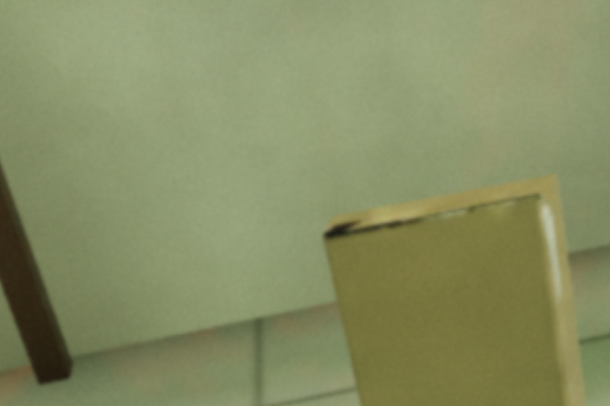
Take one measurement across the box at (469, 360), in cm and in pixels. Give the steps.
Physical span ≈ 21.4 cm
Endpoints: (355, 383), (578, 339)
Apparent span = √((578 - 355)² + (383 - 339)²) = 227 px
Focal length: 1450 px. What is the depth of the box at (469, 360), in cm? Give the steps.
Distance = focal length · physical span / apparent span = 1450 · 21.4 / 227 = 136.7 cm
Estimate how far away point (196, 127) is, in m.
1.770
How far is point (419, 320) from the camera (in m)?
1.308
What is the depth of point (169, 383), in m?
1.797
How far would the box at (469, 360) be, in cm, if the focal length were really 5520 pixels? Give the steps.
Distance = focal length · physical span / apparent span = 5520 · 21.4 / 227 = 520.4 cm
